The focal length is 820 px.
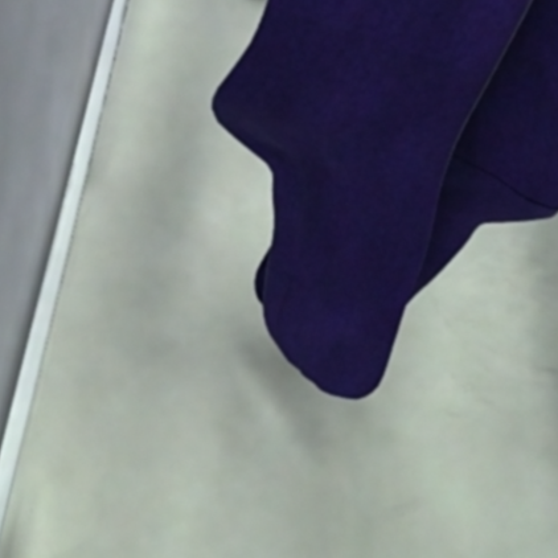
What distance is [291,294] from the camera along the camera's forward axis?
385 millimetres

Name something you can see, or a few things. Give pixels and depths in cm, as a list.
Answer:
- purple sock [353, 12]: 25.5 cm

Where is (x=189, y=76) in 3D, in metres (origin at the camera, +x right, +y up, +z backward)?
(-0.063, 0.142, -0.577)

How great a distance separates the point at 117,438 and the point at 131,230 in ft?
0.442

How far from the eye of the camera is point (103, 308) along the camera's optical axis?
1.483 ft

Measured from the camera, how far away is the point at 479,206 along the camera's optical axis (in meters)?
0.329

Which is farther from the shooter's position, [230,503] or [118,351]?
[118,351]

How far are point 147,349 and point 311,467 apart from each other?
0.107m

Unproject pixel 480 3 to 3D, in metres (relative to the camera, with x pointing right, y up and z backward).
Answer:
(0.058, 0.080, -0.248)

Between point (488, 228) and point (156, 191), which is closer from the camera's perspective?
point (156, 191)

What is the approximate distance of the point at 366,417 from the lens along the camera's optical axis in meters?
0.446

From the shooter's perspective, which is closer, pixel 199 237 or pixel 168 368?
pixel 168 368

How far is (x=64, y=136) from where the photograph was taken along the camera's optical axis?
1.639 feet

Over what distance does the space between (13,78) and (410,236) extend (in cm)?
17.4

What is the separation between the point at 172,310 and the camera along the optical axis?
461mm

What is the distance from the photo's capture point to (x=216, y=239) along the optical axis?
19.53 inches

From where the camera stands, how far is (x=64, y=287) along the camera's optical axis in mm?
455
